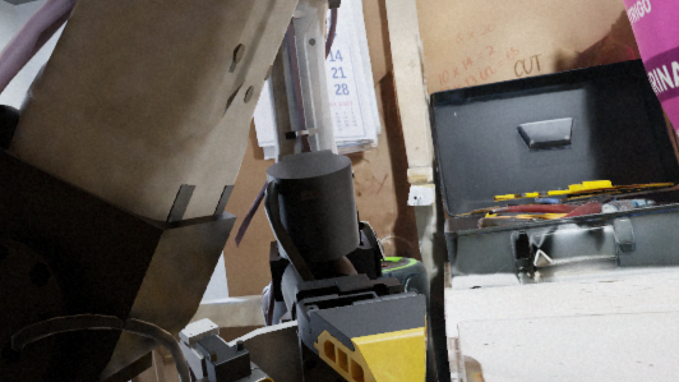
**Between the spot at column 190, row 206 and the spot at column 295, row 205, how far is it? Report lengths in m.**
0.227 metres

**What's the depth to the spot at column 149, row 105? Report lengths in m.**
0.170 metres

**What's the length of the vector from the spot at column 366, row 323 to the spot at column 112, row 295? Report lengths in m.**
0.171 metres

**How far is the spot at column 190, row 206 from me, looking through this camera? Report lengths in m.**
0.188 metres

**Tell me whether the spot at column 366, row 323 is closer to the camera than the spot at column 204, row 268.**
No

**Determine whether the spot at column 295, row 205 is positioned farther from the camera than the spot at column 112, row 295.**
Yes

